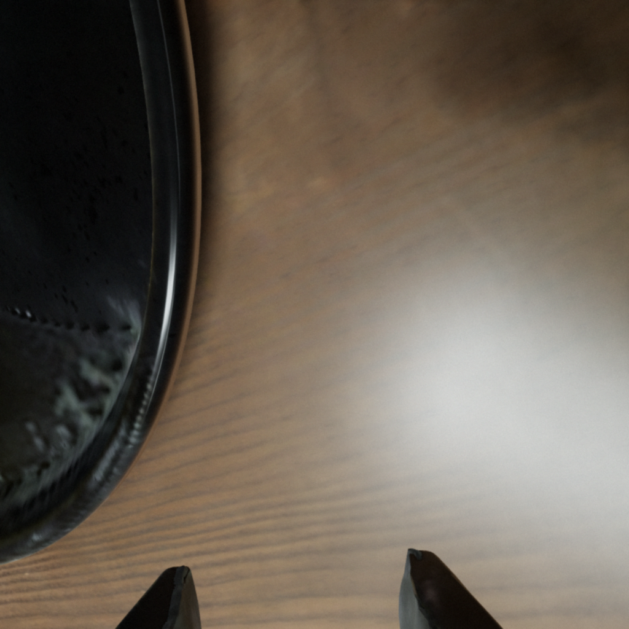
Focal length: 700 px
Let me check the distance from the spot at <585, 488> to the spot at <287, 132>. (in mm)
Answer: ~107 millimetres
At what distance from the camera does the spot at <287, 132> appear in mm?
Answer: ~158 millimetres
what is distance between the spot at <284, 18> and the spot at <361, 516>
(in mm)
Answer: ~129 millimetres
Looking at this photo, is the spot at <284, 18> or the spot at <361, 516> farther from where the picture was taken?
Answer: the spot at <361, 516>
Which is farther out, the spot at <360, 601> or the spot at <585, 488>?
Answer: the spot at <360, 601>
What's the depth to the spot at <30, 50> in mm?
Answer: ~174 millimetres
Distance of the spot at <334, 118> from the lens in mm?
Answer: ~153 millimetres
